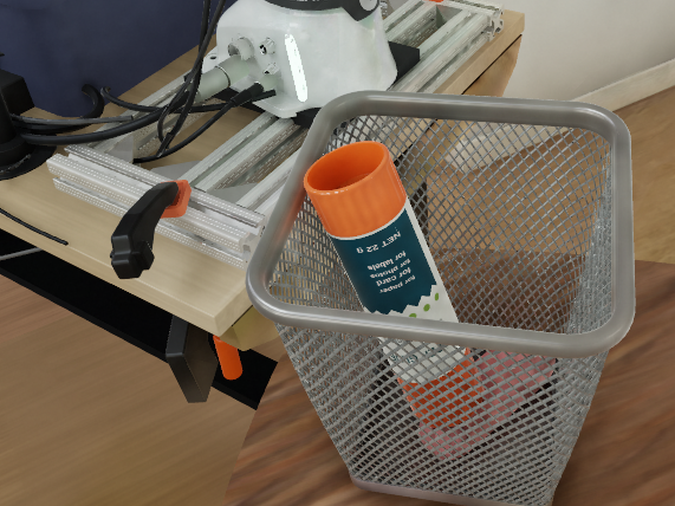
- How far away from the viewer does the glue stick @ [385, 265] sit in centimeters? Just the number.
= 25.0
- How far away from the viewer does the mesh container @ [604, 306] sit in centimeters? Just the number.
= 22.9
- How far away from the viewer does the surface at [253, 425] sit in centimeters? Just the number.
= 32.2
- How far away from the viewer does the surface at [319, 438] sit in centimeters? Just the number.
= 31.4
- How far away from the viewer does the surface at [487, 27] sit in centimeters? Just the number.
= 100.4
- How far away from the viewer does the surface at [20, 192] sit in centimeters? Just the number.
= 86.8
- What depth does the camera see the surface at [189, 343] at in centimeters? Just the number.
= 76.4
